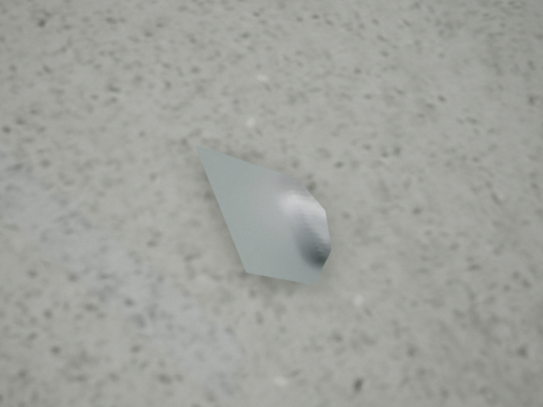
Input: What depth does the camera see the point at (225,56) at, in cm?
Output: 38.2 cm.
Input: the depth at the point at (107,229), in cm?
Output: 33.7 cm.
Input: In terms of distance to the camera, which is greater: the point at (311,277) or the point at (97,58)?
Output: The point at (97,58).
Input: Between the point at (479,35) and the point at (147,212), which is at greater depth?
Output: The point at (479,35).
Input: The point at (145,303) — depth, in cm?
Output: 32.3 cm.
Input: What's the distance between the point at (479,35) and the point at (97,58), in cm?
Output: 13.4 cm.
